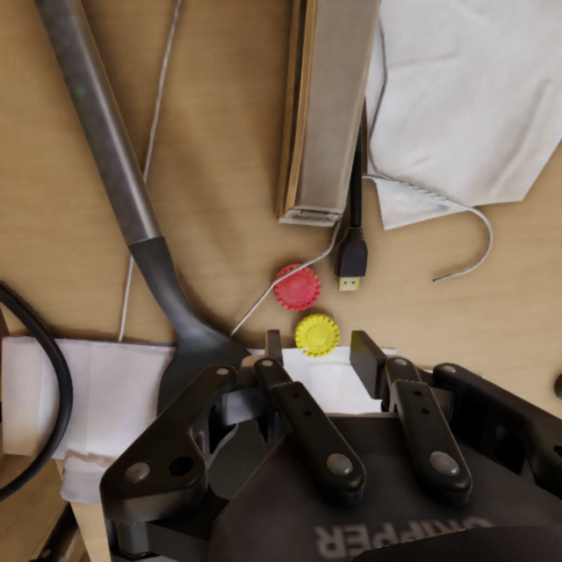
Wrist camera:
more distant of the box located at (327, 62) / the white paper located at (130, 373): the white paper
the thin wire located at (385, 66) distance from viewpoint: 164 mm
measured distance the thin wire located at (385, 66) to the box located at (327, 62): 61 mm
